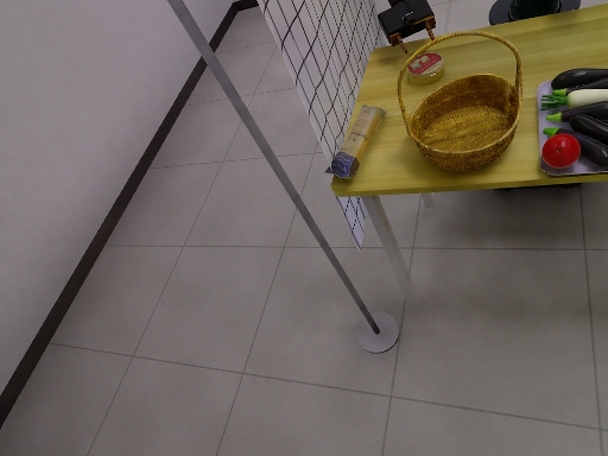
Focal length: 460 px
> distance from camera to the tin lid located at 424,64, in m? Return JSON.
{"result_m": 1.28}
> Would you say the dark eggplant located at 576,78 is behind the round gold tin located at 441,74, depth-wise, from the camera's view? Return JSON.
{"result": false}
> Can you tell how far the long food package located at 355,151 is from the camera, in m? Return JSON.
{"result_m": 1.17}
> What's the distance from my viewpoint to the red tomato located at 561,144, in m? Return JSON.
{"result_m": 0.91}
> What distance separates the wicker basket located at 492,106 from the camera, in m? Return JSON.
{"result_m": 1.12}
> Going by depth from the camera, is the surface at 406,407 the nearer one relative to the surface at 562,438? Return JSON.
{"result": false}
> In three-dimensional space, how far apart are the dark eggplant located at 576,78 and the wicker basket located at 492,106, in m? Return JSON.
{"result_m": 0.18}
> What distance is the surface at 533,194 from the camera at, in m? Return JSON.
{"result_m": 1.80}
